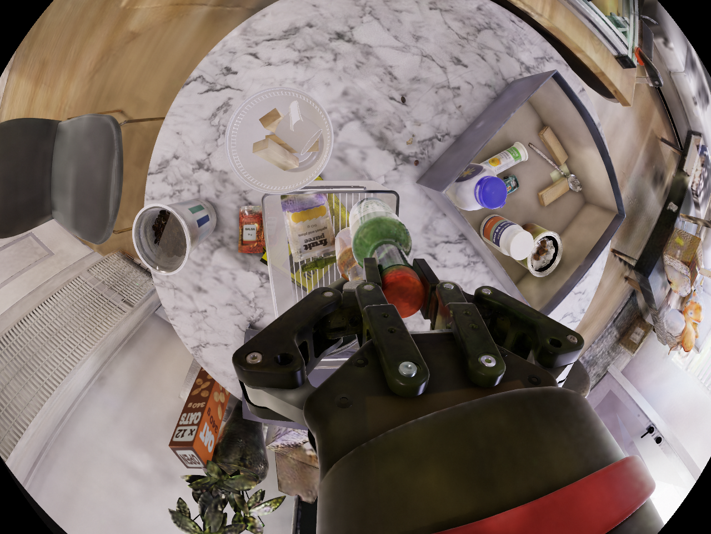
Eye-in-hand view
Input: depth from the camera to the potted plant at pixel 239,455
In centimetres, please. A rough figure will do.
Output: 55 cm
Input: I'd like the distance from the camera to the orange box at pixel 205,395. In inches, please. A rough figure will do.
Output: 23 in
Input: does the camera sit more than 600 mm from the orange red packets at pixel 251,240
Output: No
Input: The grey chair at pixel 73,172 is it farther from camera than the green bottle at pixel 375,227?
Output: Yes
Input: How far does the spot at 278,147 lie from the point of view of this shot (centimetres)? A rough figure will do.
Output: 33 cm
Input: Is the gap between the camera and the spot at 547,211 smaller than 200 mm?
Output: No
